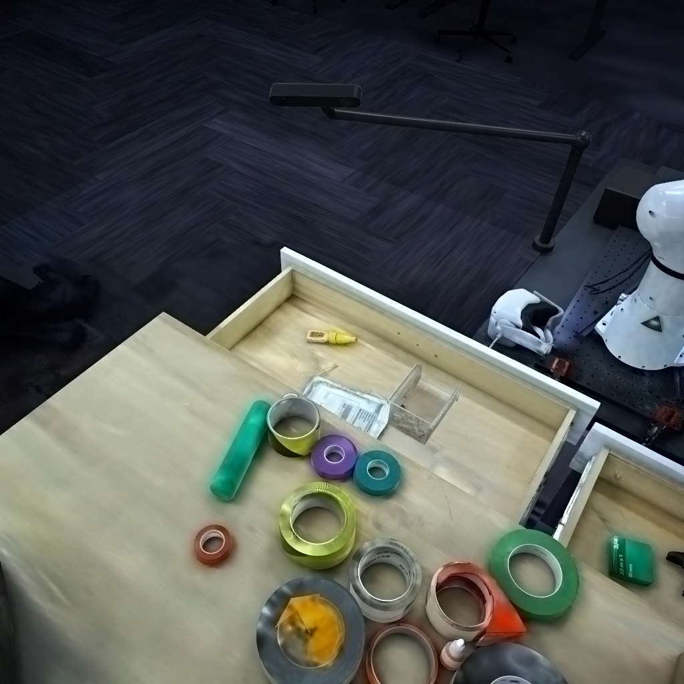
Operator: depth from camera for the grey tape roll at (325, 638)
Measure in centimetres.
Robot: Along the camera's viewing axis, the grey tape roll at (325, 638) is 71.5 centimetres out.
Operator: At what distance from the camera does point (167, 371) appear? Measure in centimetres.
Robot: Point (167, 371) appears at a camera distance of 105.1 centimetres.
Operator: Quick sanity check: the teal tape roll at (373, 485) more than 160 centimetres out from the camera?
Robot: Nope
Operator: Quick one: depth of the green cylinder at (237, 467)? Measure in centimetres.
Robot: From the lens, the green cylinder at (237, 467) is about 88.3 centimetres away.
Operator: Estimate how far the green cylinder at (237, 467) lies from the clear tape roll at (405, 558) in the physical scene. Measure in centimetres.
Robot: Going straight from the clear tape roll at (405, 558) to the green cylinder at (237, 467) covers 28.3 centimetres.
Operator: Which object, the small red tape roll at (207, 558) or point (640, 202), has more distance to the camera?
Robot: Between the small red tape roll at (207, 558) and point (640, 202), the more distant from the lens is point (640, 202).
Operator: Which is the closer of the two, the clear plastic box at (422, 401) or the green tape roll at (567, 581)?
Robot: Between the clear plastic box at (422, 401) and the green tape roll at (567, 581), the one closer to the camera is the green tape roll.
